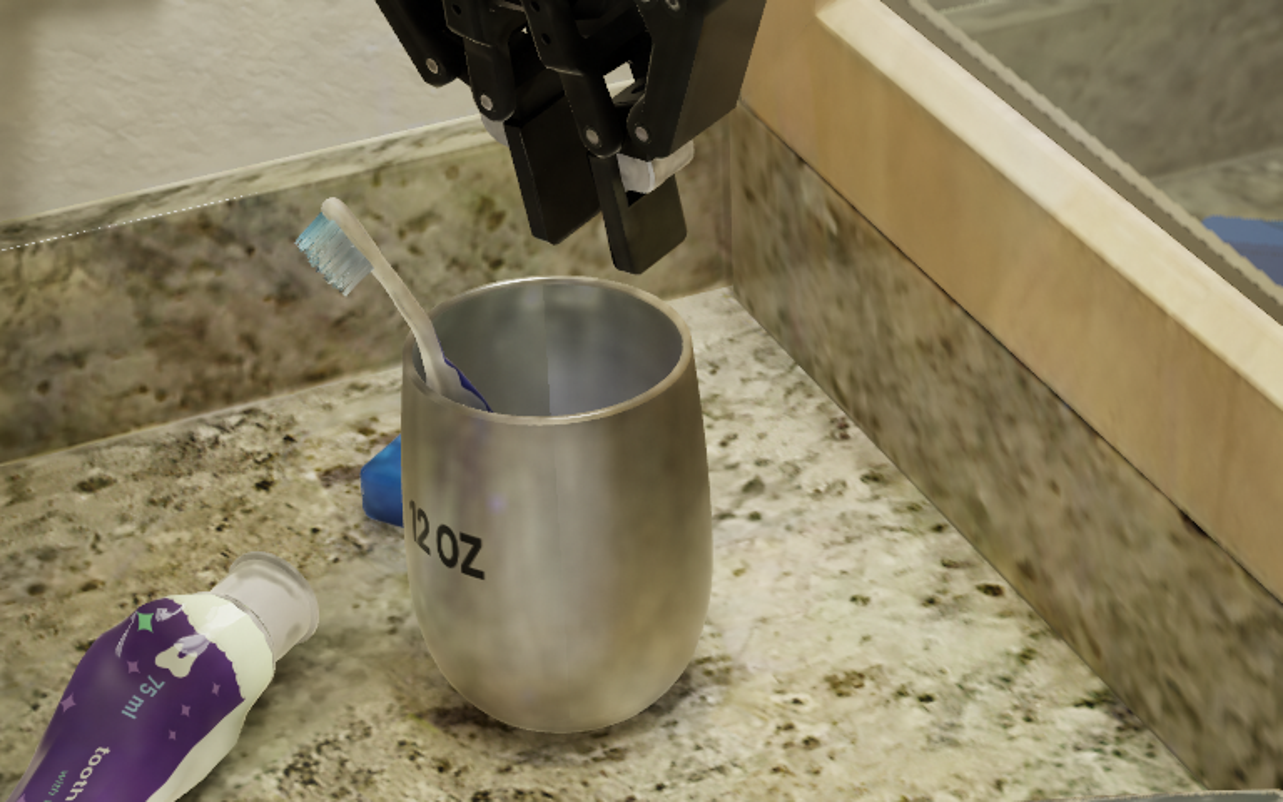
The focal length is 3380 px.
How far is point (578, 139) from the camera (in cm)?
86.5
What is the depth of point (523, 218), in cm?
111.9
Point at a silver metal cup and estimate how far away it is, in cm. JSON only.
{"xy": [522, 568], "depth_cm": 90.6}
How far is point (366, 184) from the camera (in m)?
1.089
